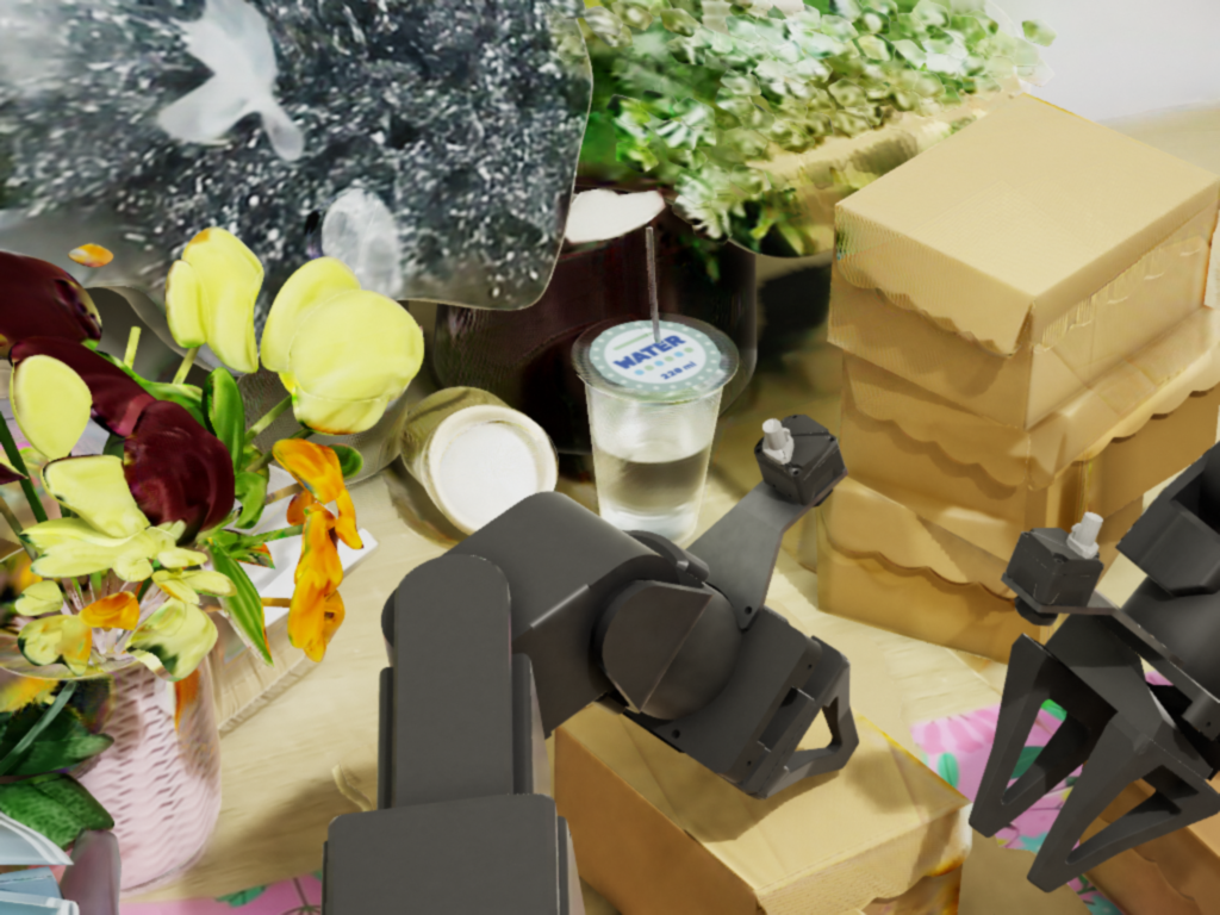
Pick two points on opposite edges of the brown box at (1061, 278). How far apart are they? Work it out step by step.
Actual size ≈ 16.1 cm
Opposite edges: (857, 190), (1173, 327)
Apparent size = √((1173 − 857)² + (327 − 190)²) = 344 px
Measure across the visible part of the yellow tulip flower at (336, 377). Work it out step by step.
Actual size ≈ 6.9 cm
Opposite edges: (327, 434), (355, 274)
Apparent size = √((355 − 327)² + (434 − 274)²) = 162 px
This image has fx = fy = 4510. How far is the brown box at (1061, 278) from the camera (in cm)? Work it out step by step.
Depth = focal length × actual size ÷ apparent size = 4510 × 16.1 ÷ 344 = 211.1 cm
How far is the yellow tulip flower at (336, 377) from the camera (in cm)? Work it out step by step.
Depth = focal length × actual size ÷ apparent size = 4510 × 6.9 ÷ 162 = 192.1 cm
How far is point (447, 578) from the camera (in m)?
1.696
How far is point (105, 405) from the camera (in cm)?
179.3
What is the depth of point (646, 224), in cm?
214.3
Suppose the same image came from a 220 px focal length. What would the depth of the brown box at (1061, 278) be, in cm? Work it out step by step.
Depth = focal length × actual size ÷ apparent size = 220 × 16.1 ÷ 344 = 10.3 cm
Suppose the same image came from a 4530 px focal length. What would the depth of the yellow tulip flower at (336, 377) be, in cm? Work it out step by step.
Depth = focal length × actual size ÷ apparent size = 4530 × 6.9 ÷ 162 = 192.9 cm
